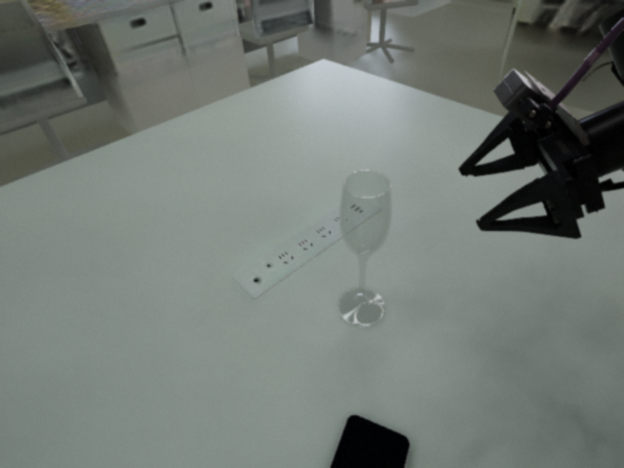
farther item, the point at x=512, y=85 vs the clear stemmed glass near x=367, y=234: the clear stemmed glass near x=367, y=234
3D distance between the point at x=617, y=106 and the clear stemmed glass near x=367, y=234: 9.7 inches
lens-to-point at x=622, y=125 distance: 12.5 inches
